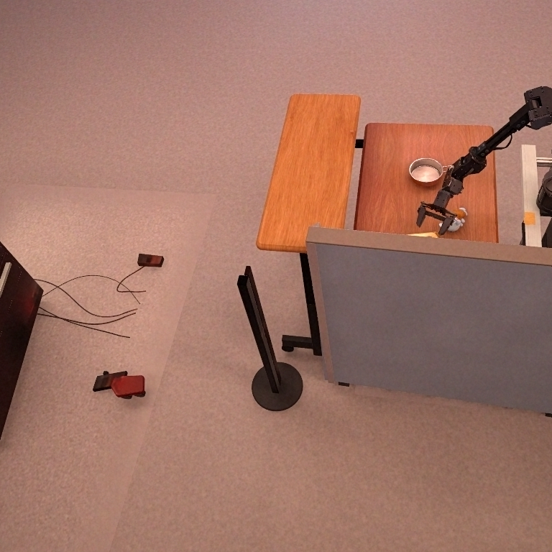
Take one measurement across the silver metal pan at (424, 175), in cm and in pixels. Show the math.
True span ~ 9.8 cm
Edge pixels: (409, 166), (440, 177)
Span in the image = sqrt((440 - 409)**2 + (177 - 166)**2) = 33 px
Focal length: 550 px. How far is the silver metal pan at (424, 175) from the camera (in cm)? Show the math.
Distance from the camera = focal length * true span / span in the image = 550 * 9.8 / 33 = 163.3 cm
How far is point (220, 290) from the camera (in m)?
2.284
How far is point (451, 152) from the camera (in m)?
1.708
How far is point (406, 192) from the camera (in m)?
1.638
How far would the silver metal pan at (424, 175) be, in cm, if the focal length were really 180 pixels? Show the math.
Distance from the camera = focal length * true span / span in the image = 180 * 9.8 / 33 = 53.5 cm
